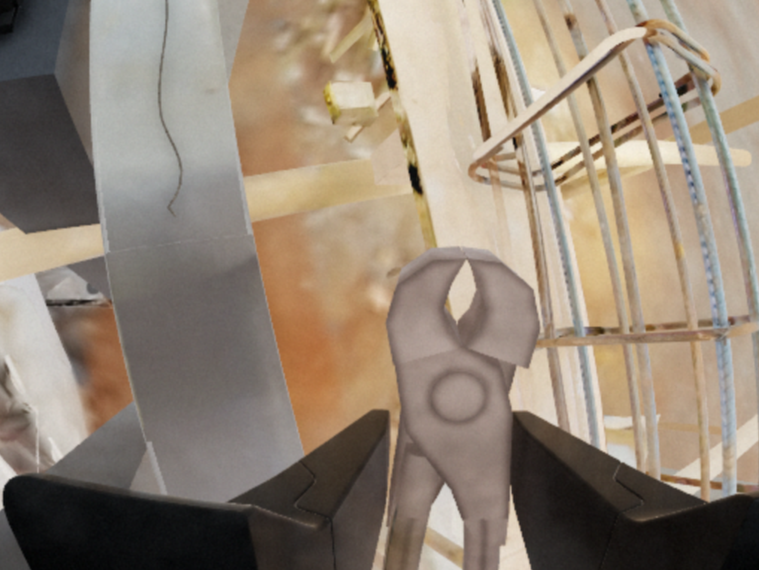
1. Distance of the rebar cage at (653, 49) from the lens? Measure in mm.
Depth: 269 millimeters.
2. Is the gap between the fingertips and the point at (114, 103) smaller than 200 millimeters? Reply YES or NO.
NO.
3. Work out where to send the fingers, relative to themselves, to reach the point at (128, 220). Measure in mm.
It needs 169 millimeters left, 42 millimeters up and 152 millimeters forward.
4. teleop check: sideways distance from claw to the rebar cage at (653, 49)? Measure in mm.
166 millimeters right, approximately.
